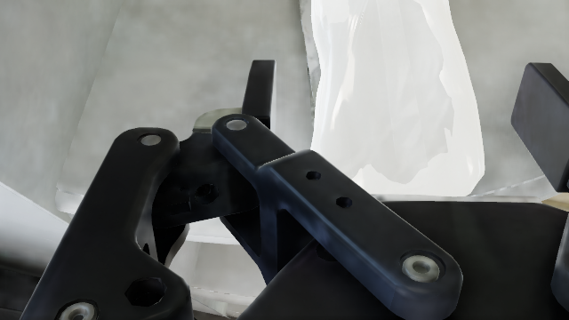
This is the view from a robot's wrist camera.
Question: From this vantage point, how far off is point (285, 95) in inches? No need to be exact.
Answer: 7

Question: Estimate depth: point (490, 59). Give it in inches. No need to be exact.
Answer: 7

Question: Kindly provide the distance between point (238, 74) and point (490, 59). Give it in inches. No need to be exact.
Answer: 4

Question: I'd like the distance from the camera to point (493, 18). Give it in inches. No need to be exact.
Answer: 8

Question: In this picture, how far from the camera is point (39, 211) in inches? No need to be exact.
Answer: 7

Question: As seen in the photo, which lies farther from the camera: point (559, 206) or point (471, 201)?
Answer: point (559, 206)

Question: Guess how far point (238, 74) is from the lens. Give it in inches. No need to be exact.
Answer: 7

